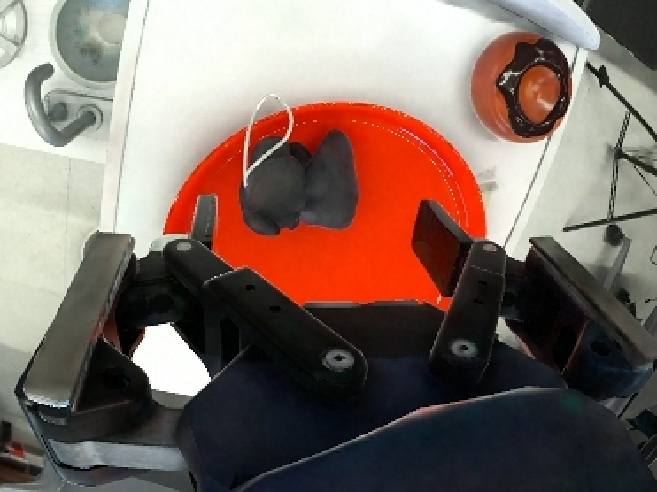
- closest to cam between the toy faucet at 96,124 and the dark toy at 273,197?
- the dark toy
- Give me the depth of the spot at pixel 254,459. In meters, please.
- 0.064 m
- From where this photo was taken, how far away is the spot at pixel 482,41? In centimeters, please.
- 20.8 cm
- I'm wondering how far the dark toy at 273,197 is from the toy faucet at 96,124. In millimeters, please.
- 455 mm
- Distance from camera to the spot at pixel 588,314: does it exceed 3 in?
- yes
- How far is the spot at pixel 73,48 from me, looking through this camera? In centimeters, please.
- 48.9 cm
